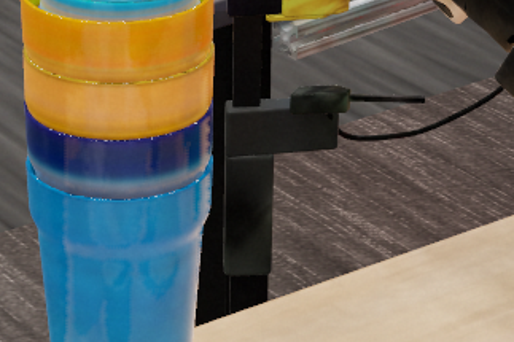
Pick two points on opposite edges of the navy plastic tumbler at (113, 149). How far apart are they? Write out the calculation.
Physical span ≈ 8.5 cm
Edges: (27, 151), (211, 148)
Span in the image = √((211 - 27)² + (151 - 148)²) = 184 px
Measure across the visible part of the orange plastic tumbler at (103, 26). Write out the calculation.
Physical span ≈ 8.5 cm
Edges: (22, 26), (212, 28)
Span in the image = √((212 - 22)² + (28 - 26)²) = 190 px
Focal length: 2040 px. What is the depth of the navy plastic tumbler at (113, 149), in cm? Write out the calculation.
Distance = focal length · physical span / span in the image = 2040 · 8.5 / 184 = 94.2 cm
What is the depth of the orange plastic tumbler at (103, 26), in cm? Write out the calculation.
Distance = focal length · physical span / span in the image = 2040 · 8.5 / 190 = 91.3 cm
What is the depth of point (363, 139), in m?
1.46
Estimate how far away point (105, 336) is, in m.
0.97
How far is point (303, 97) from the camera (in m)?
1.38
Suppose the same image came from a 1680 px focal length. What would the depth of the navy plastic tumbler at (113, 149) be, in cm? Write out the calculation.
Distance = focal length · physical span / span in the image = 1680 · 8.5 / 184 = 77.6 cm
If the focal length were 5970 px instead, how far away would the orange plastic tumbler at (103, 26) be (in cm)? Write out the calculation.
Distance = focal length · physical span / span in the image = 5970 · 8.5 / 190 = 267.1 cm
